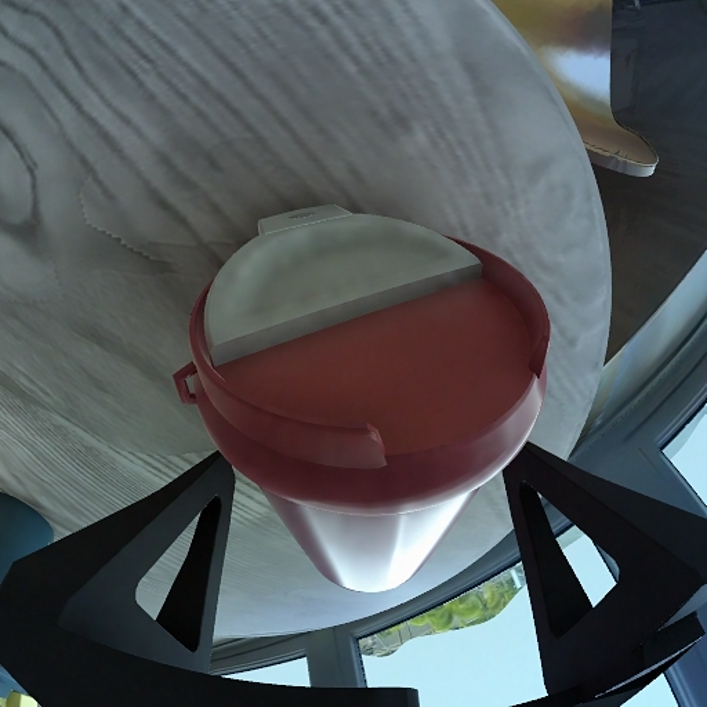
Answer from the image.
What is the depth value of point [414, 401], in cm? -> 6.4
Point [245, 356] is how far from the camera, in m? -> 0.075
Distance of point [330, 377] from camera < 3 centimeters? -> No.
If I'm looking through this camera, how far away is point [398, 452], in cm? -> 5.5
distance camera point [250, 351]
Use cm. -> 7.5
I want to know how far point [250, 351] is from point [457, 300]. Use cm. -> 5.2
